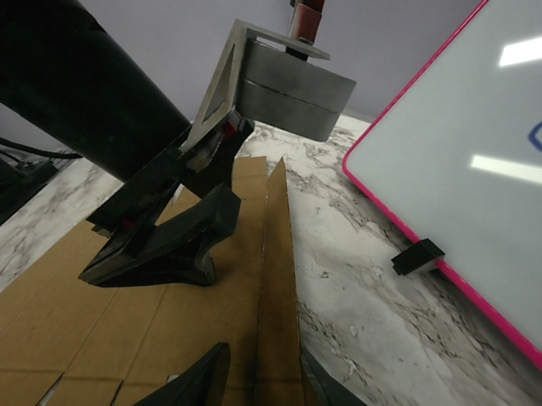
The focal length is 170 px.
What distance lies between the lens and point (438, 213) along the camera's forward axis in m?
0.13

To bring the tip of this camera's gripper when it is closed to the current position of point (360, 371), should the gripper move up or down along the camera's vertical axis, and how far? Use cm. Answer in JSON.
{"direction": "down", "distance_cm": 2.6}

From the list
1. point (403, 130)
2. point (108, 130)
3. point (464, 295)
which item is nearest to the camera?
point (108, 130)

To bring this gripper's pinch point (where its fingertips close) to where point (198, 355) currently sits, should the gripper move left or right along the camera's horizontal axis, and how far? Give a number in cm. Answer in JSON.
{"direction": "left", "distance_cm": 4.6}

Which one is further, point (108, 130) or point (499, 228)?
point (499, 228)

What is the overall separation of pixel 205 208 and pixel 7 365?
226 millimetres

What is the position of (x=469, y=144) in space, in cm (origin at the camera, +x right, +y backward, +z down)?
(15.1, -12.6, -4.4)

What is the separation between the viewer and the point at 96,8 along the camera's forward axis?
1.408 feet

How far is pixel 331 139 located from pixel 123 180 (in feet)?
1.12

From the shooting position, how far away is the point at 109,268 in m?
0.08

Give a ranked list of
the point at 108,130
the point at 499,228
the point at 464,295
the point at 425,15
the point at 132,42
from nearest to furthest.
1. the point at 108,130
2. the point at 499,228
3. the point at 464,295
4. the point at 425,15
5. the point at 132,42

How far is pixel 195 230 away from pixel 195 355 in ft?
0.38

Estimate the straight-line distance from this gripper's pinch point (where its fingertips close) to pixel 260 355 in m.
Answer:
0.03

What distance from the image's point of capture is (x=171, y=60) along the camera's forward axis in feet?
1.74

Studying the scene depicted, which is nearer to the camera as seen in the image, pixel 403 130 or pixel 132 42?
pixel 403 130

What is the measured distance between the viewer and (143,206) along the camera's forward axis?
0.346 ft

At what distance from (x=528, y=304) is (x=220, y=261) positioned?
0.668 feet

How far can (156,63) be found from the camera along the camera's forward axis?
0.52 metres

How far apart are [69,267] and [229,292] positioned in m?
0.20

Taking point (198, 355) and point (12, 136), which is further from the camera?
point (12, 136)

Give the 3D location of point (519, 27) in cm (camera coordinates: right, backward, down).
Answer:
(18.7, -12.5, -13.2)

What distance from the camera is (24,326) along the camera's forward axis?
0.15 meters

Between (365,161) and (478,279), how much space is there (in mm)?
137

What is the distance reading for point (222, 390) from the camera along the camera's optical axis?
8.3 centimetres

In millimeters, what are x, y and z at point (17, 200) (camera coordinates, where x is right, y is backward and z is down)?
(-492, -323, -5)

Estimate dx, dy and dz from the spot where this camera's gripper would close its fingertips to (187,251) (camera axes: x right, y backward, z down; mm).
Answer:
(-37, 10, -54)

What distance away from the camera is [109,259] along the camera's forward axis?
0.08 m
